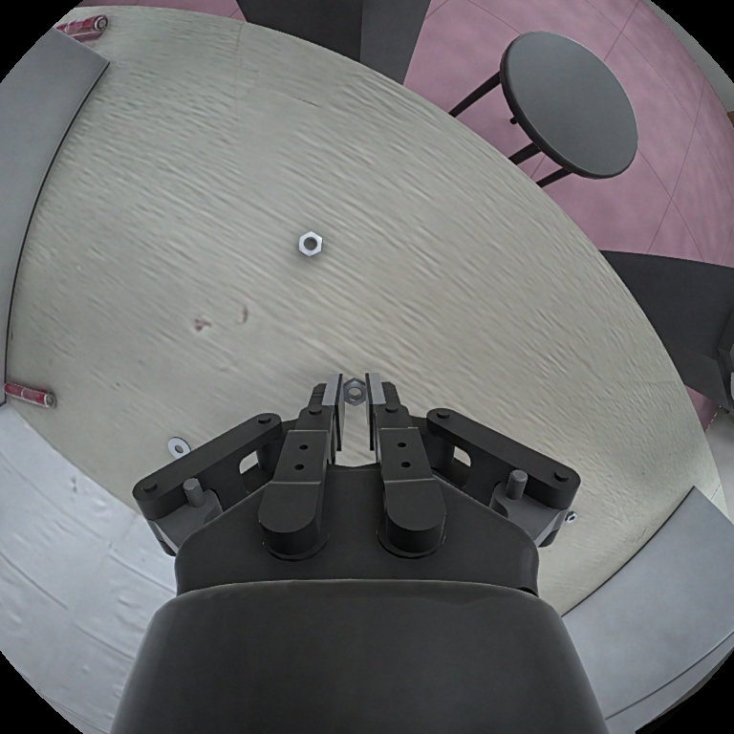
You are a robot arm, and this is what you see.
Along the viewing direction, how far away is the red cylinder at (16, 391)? 17.4 centimeters
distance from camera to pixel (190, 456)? 8.7 centimeters
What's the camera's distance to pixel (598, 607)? 31.1 centimeters
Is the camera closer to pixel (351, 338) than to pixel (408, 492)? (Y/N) N
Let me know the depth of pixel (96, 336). 17.4 centimeters
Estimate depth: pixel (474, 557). 5.5 centimeters
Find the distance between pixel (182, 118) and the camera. 13.1 centimeters
